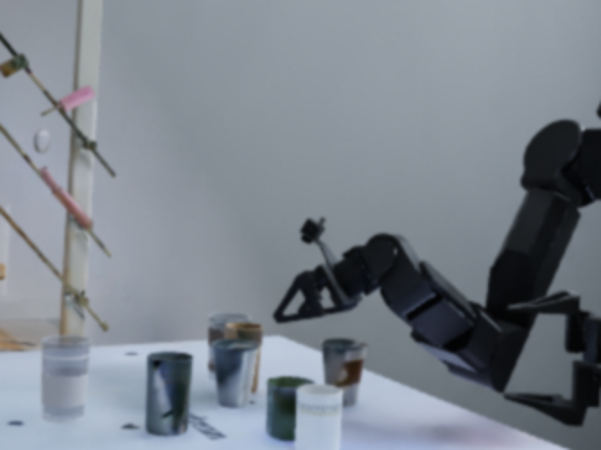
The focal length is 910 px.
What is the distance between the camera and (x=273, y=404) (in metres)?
1.369

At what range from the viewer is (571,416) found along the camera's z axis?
1039mm

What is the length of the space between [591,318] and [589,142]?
515 millimetres

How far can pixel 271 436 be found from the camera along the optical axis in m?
1.374

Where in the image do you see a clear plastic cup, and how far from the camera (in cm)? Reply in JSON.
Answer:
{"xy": [69, 361], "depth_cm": 139.5}

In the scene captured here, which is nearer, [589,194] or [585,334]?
[585,334]

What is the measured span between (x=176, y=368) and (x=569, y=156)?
0.719 metres

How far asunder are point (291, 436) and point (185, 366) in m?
0.187

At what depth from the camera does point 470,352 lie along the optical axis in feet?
4.511

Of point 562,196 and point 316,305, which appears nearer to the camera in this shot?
point 316,305

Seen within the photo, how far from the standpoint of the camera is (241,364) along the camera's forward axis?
1526 mm

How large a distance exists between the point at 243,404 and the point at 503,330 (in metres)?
0.446

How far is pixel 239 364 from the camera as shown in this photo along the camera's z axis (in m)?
1.524

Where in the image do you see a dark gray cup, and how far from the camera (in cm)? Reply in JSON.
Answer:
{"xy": [169, 368], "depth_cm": 135.4}

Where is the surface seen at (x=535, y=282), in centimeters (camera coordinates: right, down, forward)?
(37.8, 9.2, 147.2)

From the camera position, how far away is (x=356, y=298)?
53.16 inches

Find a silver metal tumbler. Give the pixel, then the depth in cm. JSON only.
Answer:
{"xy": [230, 382], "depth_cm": 152.9}

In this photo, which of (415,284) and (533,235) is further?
(533,235)

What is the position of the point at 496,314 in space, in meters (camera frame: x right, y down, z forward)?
(0.325, 0.148, 1.523)

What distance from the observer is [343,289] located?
1313 mm

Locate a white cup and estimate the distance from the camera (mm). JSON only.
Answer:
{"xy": [314, 416], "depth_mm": 1245}
